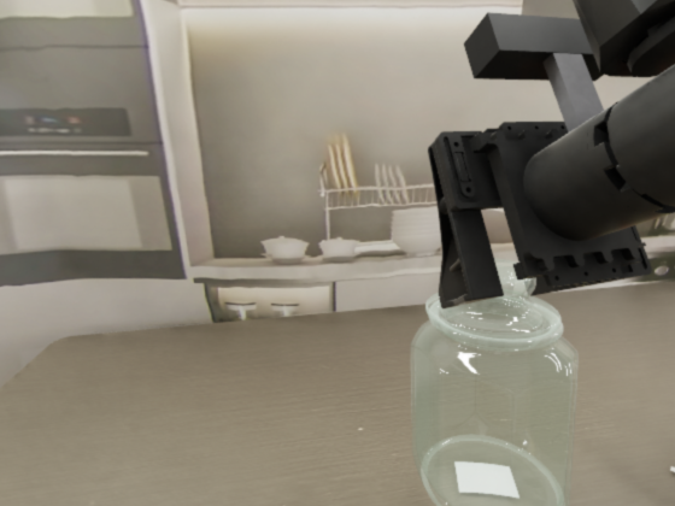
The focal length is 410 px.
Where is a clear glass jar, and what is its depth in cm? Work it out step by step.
Pixel: (509, 492)
Edge pixels: (412, 425), (573, 434)
Size in the image = √((573 - 412)² + (434 - 425)²) = 161 px
Physical size ≈ 11.1 cm
Distance = focal length · physical size / size in the image = 410 · 11.1 / 161 = 28.3 cm
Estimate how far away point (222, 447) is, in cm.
38.0
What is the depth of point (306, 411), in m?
0.429
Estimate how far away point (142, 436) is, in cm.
39.8
